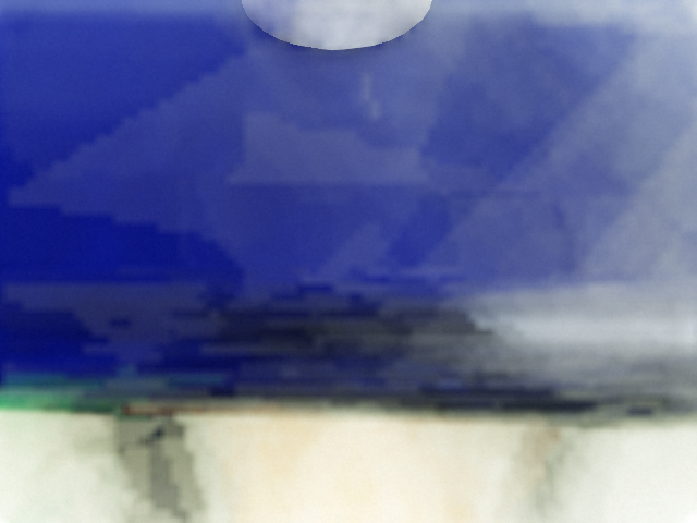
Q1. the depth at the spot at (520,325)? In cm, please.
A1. I'd say 2.2 cm.

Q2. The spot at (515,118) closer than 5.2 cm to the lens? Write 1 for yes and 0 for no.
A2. 1

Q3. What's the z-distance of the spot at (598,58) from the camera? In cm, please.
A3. 3.0 cm or so.

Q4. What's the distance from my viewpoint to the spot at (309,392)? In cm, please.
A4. About 2.3 cm.

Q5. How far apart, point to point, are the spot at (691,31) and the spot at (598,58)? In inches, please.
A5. The distance is about 0.2 in.

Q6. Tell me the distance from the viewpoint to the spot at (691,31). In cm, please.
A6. 3.1 cm.

